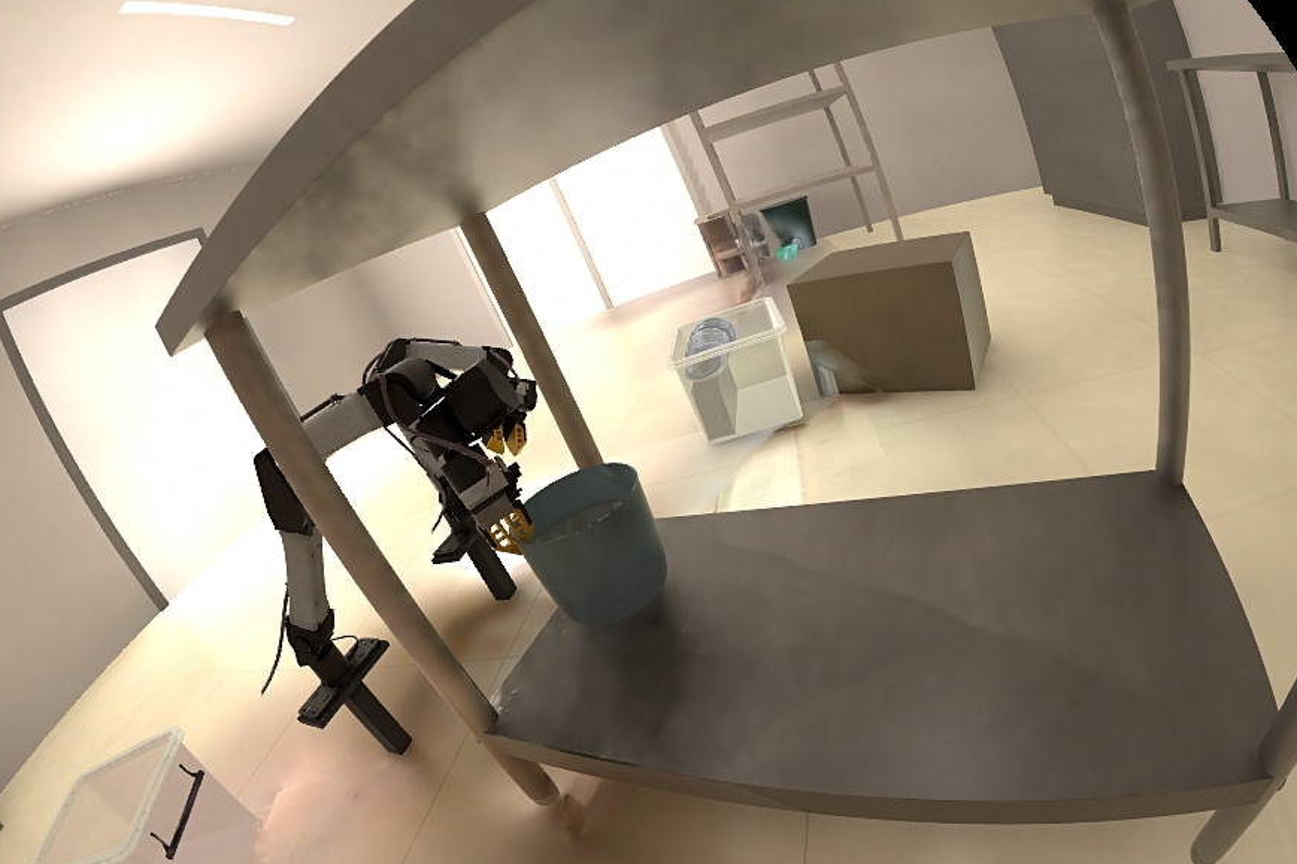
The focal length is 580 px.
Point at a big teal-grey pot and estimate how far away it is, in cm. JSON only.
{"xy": [630, 543], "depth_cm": 67.6}
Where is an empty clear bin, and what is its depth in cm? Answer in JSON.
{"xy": [161, 805], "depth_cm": 72.9}
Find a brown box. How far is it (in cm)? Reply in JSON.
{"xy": [876, 327], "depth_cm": 131.5}
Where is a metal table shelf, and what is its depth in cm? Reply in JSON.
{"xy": [894, 645], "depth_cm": 53.1}
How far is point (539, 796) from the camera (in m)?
0.76
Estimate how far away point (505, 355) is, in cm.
120.8
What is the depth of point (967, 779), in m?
0.37
